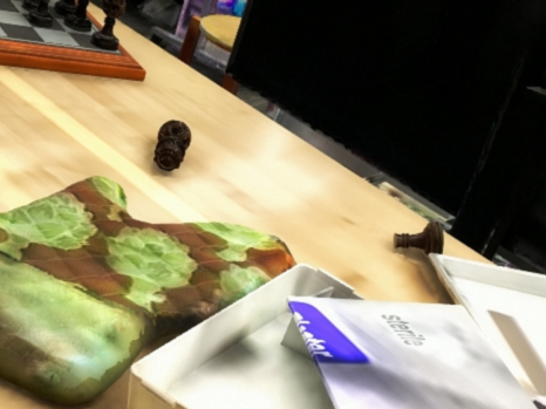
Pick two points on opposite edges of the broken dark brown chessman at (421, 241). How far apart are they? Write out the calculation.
Real span ≈ 3.8 cm
Opposite edges: (403, 248), (443, 235)
Span in pixels = sqrt((443 - 403)^2 + (248 - 235)^2) = 42 px
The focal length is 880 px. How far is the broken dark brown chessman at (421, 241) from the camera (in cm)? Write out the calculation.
Depth = focal length * real span / span in pixels = 880 * 3.8 / 42 = 79.6 cm
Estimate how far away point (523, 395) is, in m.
0.564
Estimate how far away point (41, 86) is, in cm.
86.3
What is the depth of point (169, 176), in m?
0.783
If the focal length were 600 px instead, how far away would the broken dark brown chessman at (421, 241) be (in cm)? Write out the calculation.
Depth = focal length * real span / span in pixels = 600 * 3.8 / 42 = 54.3 cm
